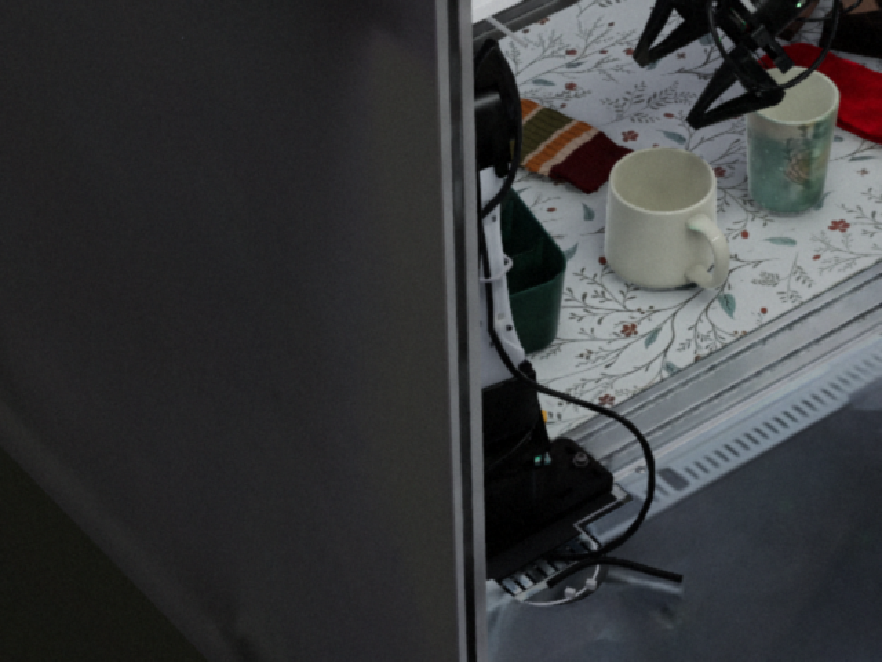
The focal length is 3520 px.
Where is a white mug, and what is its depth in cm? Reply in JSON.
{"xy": [666, 213], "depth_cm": 306.4}
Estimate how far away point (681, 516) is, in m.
2.901
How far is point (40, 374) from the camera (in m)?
2.989
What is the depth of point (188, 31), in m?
2.445
